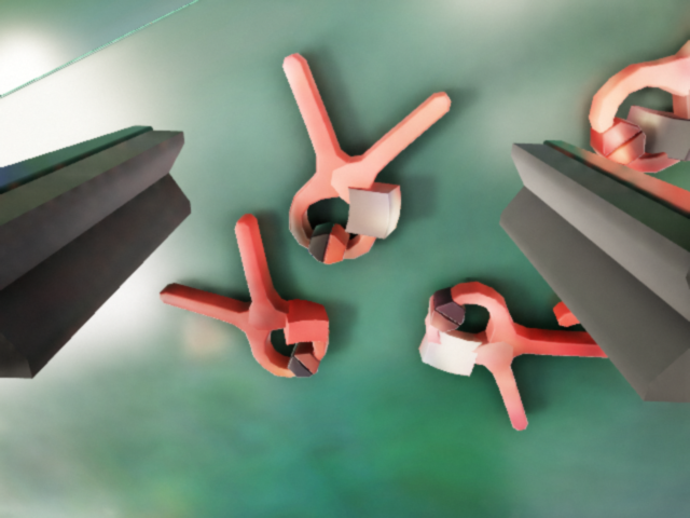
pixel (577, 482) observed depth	30 centimeters
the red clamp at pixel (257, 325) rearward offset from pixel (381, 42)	5 centimeters
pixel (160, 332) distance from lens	29 centimeters
